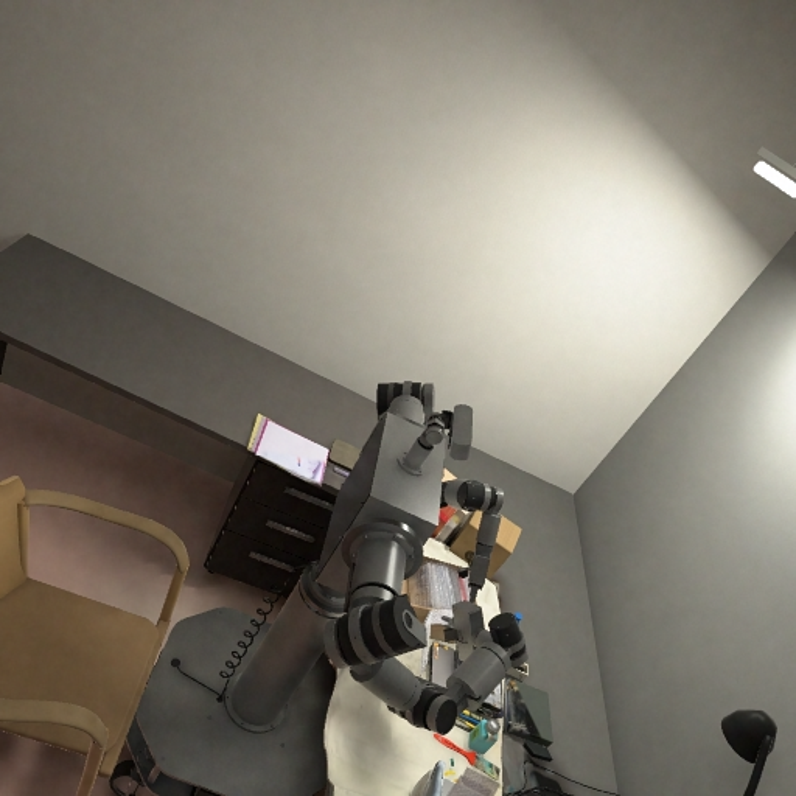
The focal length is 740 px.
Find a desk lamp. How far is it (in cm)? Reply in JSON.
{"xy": [743, 739], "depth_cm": 160.7}
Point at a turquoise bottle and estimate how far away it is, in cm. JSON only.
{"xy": [488, 737], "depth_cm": 195.3}
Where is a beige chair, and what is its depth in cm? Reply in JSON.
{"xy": [69, 675], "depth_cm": 194.5}
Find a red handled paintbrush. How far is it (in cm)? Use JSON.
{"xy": [488, 767], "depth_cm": 195.6}
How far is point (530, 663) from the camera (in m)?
2.332
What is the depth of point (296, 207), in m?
2.681
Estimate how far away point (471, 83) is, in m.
2.398
